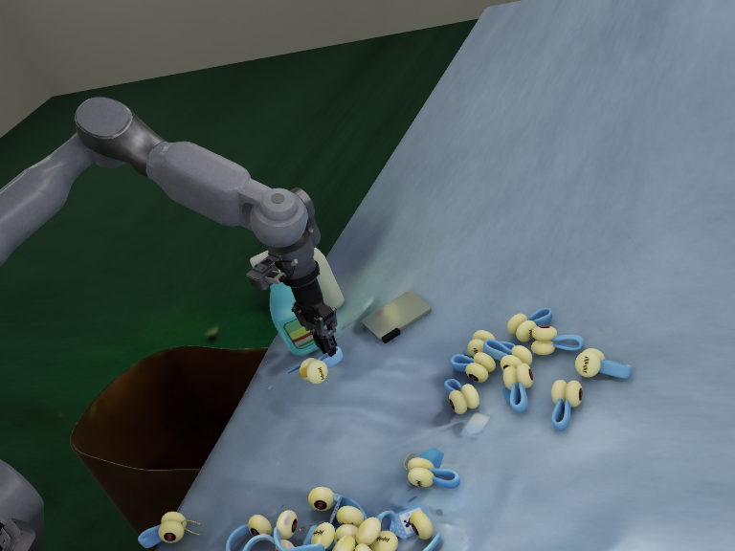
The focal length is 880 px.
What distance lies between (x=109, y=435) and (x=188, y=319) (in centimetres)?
117.8

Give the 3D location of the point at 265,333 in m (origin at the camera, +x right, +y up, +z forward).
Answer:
(-0.366, -0.208, 3.159)

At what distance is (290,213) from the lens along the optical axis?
1.437 metres

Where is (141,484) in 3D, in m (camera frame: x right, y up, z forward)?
(-0.509, -0.470, 1.975)

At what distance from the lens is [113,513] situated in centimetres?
266.4

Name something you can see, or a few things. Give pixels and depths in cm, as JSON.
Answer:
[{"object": "yellow blue accessory", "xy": [315, 375], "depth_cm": 157.7}]

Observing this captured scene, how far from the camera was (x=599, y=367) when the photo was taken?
1454 mm

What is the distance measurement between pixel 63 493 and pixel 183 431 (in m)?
0.662

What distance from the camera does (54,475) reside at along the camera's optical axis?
2.907 metres

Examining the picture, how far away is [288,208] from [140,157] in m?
0.286

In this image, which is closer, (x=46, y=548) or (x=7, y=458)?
(x=46, y=548)

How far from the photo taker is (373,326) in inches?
70.04

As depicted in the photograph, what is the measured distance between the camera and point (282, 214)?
1430 mm

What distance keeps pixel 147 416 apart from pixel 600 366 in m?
1.341

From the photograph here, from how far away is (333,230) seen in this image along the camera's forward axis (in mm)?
3589

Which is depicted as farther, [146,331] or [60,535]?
[146,331]

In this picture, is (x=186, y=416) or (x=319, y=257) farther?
(x=186, y=416)

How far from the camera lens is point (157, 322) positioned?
3468 mm
